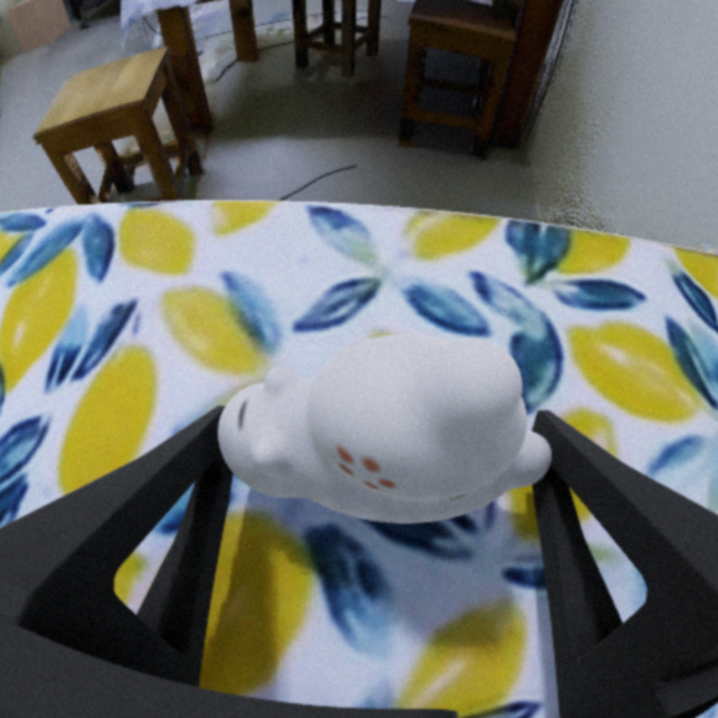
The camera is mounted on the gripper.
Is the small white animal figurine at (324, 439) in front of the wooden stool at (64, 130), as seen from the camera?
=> Yes.
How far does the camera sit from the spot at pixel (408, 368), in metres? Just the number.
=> 0.063
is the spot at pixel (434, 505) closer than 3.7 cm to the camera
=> No.
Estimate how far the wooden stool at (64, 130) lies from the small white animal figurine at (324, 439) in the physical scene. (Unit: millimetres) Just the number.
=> 1081
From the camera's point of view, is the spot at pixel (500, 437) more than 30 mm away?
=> Yes.
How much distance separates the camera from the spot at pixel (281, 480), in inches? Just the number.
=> 3.7
